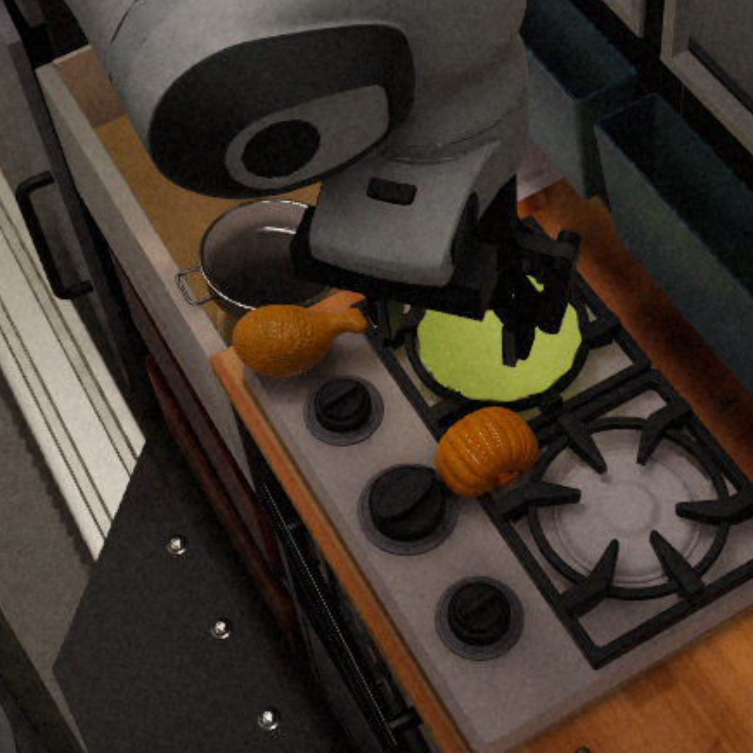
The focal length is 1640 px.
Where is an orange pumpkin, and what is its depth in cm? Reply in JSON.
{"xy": [469, 459], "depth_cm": 99.9}
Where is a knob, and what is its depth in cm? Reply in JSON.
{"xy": [400, 508], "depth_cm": 100.0}
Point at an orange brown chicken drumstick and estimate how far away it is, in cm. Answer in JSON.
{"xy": [305, 331], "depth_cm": 106.6}
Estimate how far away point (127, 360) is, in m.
1.669
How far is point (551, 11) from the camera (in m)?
1.102
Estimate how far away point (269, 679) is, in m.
1.409
